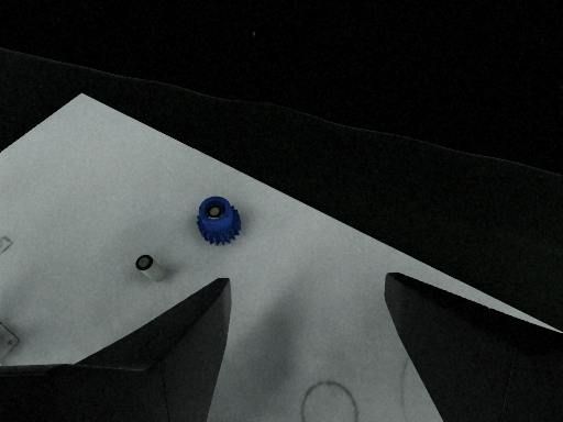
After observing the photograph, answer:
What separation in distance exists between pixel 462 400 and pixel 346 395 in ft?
0.234

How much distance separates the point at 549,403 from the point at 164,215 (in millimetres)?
167

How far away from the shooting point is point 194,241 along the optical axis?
16.5 cm

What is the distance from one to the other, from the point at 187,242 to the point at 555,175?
23.2cm

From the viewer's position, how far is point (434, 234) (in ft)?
0.570

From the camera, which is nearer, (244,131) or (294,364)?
(294,364)

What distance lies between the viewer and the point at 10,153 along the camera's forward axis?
0.641ft

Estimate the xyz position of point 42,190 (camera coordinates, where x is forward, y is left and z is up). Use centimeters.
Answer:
(18.1, 14.2, 1.2)

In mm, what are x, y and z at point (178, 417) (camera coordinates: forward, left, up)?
(61, 21, -41)

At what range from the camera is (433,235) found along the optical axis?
0.173 metres

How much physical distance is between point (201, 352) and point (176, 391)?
0.044 feet

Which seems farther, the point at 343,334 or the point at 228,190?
the point at 228,190

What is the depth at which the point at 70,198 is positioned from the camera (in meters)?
0.178

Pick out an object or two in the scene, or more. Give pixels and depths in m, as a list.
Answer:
- small blue gear [227, 221]: 0.152 m

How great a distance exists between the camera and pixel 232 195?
18.0 centimetres

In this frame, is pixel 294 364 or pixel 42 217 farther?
pixel 42 217

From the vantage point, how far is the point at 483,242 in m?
0.171

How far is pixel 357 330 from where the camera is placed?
0.467 ft
